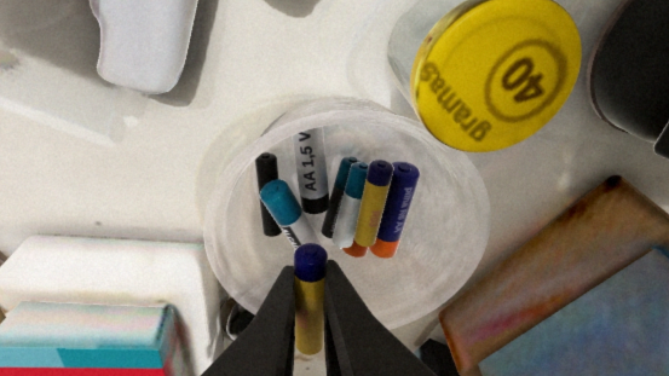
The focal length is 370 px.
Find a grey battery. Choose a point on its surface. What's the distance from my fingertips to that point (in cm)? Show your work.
Where the fingertips would meet: at (309, 279), depth: about 11.4 cm
Grey battery: at (310, 191), depth: about 16.1 cm
Ahead = object depth - fingertip depth = 16.1 - 11.4 = 4.7 cm
Right of the fingertips: about 0.1 cm
Down from the fingertips: about -2.7 cm
Total distance = sqrt(ahead^2 + right^2 + down^2) = sqrt(4.7^2 + 0.1^2 + (-2.7)^2) = 5.4 cm
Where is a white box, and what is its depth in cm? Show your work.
Pixel: (134, 278)
Edge pixels: (19, 247), (222, 324)
Size in pixels = sqrt((222 - 19)^2 + (324 - 247)^2) = 217 px
Physical size: about 10.6 cm
Distance from the camera = focal length * physical size / size in pixels = 370 * 10.6 / 217 = 18.1 cm
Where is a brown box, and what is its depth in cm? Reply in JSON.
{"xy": [553, 275], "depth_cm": 17.1}
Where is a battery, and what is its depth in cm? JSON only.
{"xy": [402, 171], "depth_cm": 14.8}
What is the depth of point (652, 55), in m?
0.123
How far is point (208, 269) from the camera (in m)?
0.182
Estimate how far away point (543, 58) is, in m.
0.097
